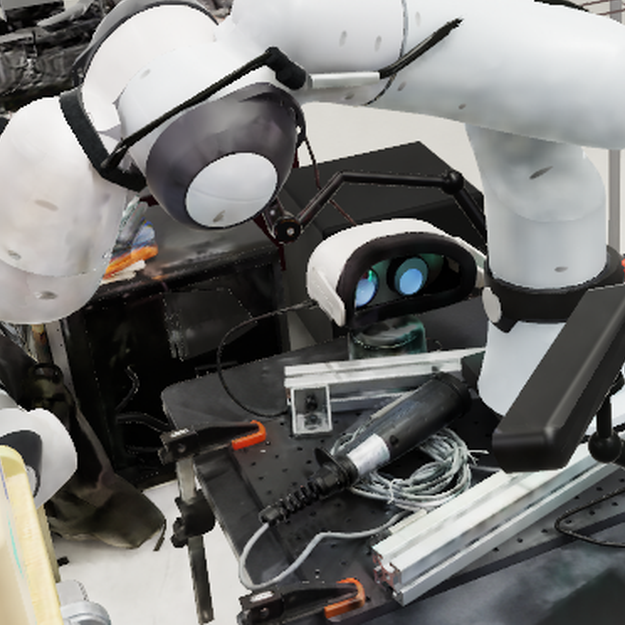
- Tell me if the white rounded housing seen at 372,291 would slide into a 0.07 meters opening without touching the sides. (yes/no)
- no
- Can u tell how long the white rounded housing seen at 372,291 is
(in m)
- 0.20 meters
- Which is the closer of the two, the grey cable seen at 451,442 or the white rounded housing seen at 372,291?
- the grey cable
